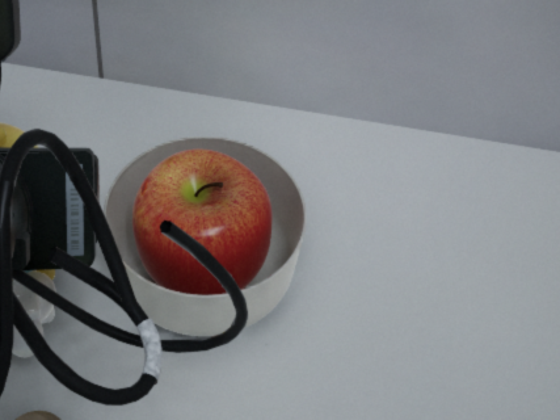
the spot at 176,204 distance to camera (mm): 628
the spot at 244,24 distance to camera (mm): 722
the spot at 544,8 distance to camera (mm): 674
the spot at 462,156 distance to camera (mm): 756
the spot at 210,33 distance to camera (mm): 733
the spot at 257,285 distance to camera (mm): 616
